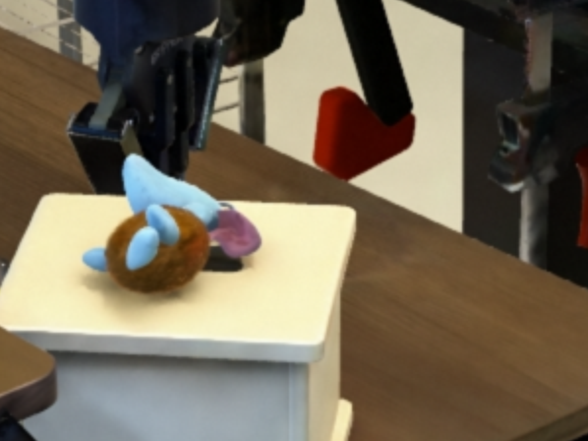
The photo places the plush toy at [170, 258] at a depth of 1.58 m.
Of the two, pixel [380, 38] and pixel [101, 335], the one nearest the camera is pixel [101, 335].
Between pixel [396, 58] and pixel [115, 4], the one that comes first in depth is pixel [115, 4].
The actual distance between the plush toy at [170, 258] and pixel [101, 335] is close to 0.05 m.
